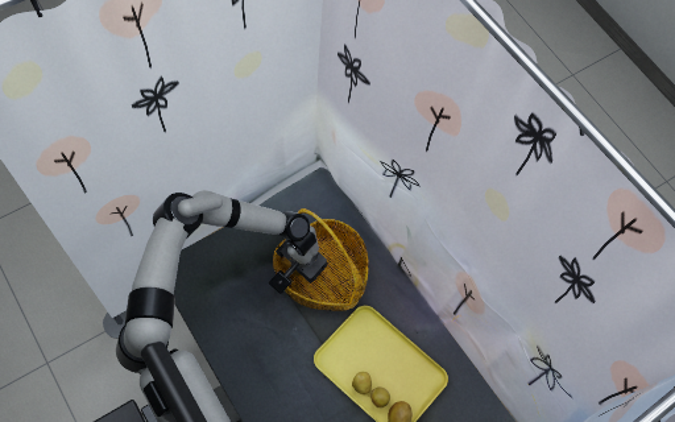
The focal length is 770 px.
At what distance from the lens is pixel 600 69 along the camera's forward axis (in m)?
3.341

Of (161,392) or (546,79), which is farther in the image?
(161,392)

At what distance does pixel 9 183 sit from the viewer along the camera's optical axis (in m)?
2.949

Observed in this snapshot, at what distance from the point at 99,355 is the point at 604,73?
2.364 meters

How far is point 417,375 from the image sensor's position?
1.978 m

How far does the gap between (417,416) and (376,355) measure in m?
0.184

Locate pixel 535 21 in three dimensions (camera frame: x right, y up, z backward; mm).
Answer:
(885, 844, -3431)

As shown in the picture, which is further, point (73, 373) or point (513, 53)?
point (73, 373)

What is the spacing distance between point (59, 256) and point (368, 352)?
1.403 meters

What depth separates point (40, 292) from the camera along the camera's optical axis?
277.6cm

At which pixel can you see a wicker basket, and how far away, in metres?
(356, 278), 1.849 metres

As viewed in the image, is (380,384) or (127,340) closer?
(127,340)

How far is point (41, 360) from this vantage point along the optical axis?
267.3 cm

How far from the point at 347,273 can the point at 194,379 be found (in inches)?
27.45

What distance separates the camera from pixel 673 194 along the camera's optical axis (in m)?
3.099

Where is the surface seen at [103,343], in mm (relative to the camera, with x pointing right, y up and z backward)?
(-825, -467, -2711)

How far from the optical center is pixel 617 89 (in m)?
3.302

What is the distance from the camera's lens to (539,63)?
131.26 inches
